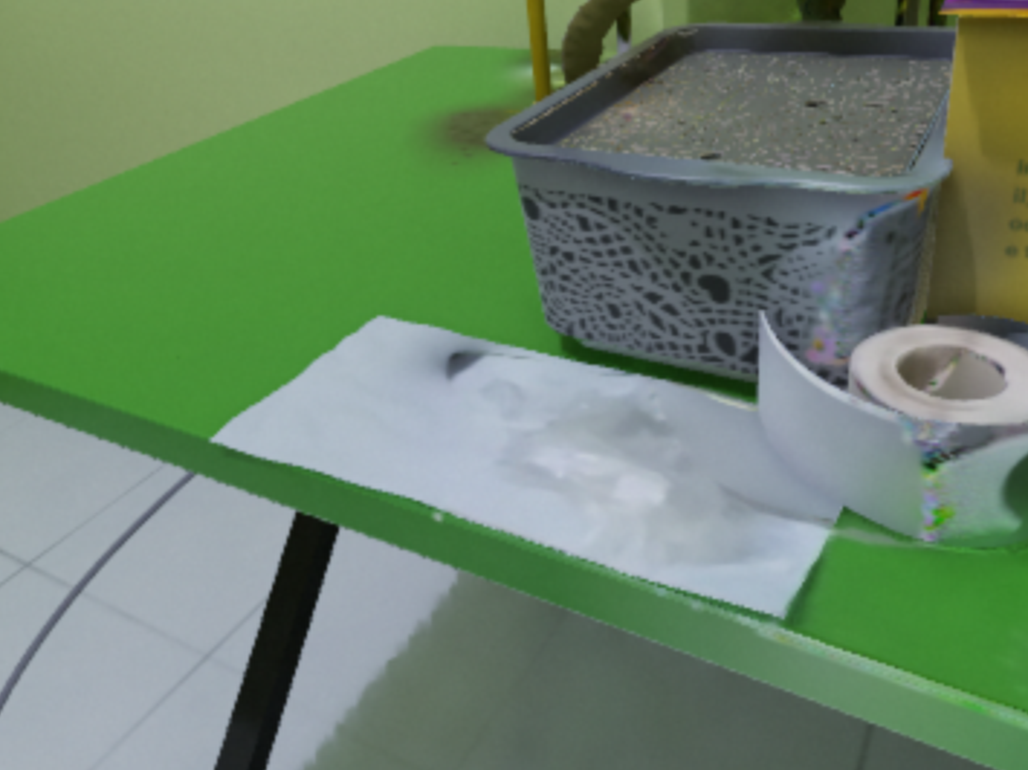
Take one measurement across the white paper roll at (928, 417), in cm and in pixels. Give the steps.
True size: about 7.8 cm
Opposite edges: (927, 540), (929, 324)
Size in the image = sqrt((929 - 927)^2 + (540 - 324)^2) = 216 px
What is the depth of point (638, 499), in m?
0.33
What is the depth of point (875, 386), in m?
0.30
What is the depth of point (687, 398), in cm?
37.9
